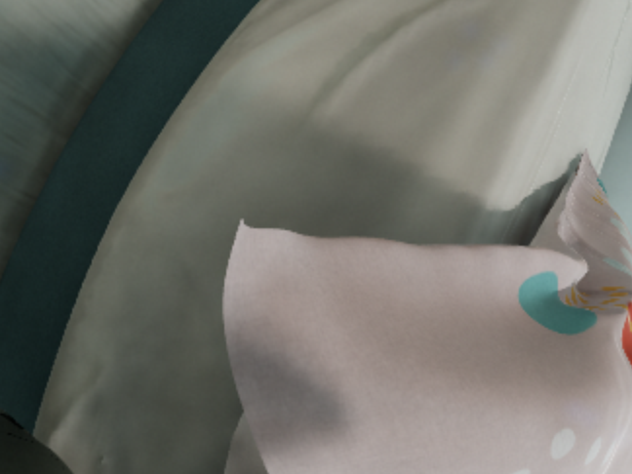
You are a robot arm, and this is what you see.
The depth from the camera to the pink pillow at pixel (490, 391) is 0.13 metres.
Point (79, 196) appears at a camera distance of 0.46 metres.
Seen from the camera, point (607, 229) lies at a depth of 0.43 metres.
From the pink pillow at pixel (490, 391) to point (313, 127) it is 0.24 metres.
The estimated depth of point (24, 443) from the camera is 0.27 metres.
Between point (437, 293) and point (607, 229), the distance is 0.35 metres.
